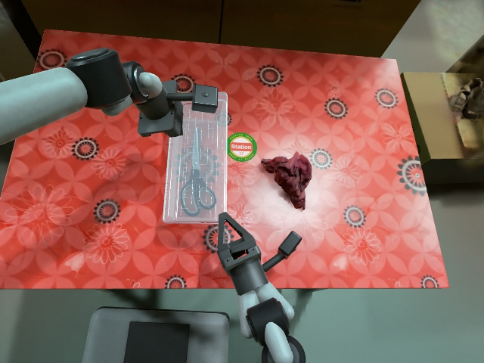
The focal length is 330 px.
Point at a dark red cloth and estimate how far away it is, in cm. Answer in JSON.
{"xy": [293, 169], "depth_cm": 71.9}
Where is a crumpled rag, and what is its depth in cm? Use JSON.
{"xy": [460, 99], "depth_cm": 145.8}
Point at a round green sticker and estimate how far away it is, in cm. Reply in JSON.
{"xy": [239, 143], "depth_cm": 77.5}
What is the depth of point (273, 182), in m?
0.749
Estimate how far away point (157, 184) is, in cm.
71.3
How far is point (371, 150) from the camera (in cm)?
81.3
